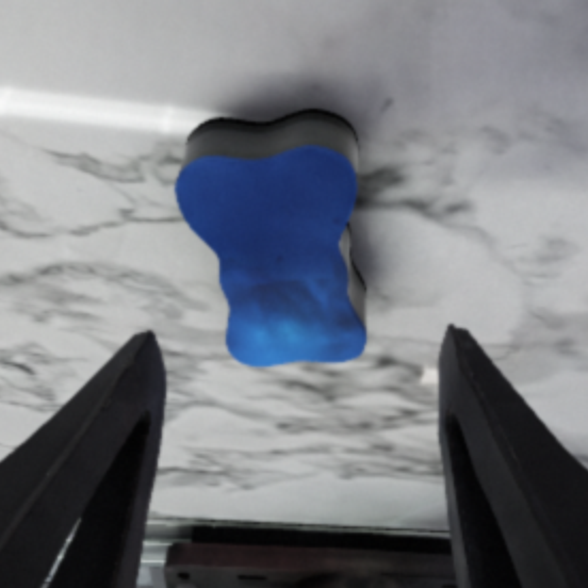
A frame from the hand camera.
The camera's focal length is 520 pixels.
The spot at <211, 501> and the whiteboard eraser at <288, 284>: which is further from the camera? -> spot at <211, 501>
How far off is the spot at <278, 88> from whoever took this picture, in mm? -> 107
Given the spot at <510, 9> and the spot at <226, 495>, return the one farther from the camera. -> spot at <226, 495>
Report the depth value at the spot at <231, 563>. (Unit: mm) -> 280
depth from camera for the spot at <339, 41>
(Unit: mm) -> 99
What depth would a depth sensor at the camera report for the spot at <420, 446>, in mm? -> 220
